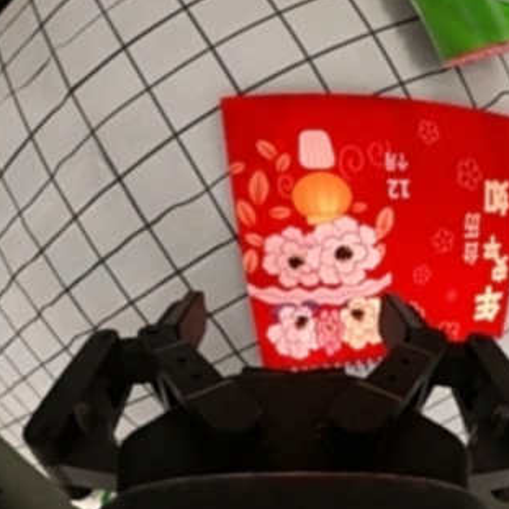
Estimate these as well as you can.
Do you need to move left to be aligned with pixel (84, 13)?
Yes.
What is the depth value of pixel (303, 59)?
Approx. 160 millimetres.
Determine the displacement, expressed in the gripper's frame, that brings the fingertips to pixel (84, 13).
It's 145 millimetres to the left, 193 millimetres up and 42 millimetres forward in the gripper's frame.
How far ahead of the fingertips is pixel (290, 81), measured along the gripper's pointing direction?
Approx. 51 millimetres.
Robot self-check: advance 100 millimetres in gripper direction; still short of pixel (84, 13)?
No.
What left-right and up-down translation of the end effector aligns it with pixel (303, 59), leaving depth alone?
7 millimetres to the right / 135 millimetres up.
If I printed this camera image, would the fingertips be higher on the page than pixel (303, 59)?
No.
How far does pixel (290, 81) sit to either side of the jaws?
1 millimetre to the left.
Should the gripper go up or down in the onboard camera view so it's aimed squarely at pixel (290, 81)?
Up.
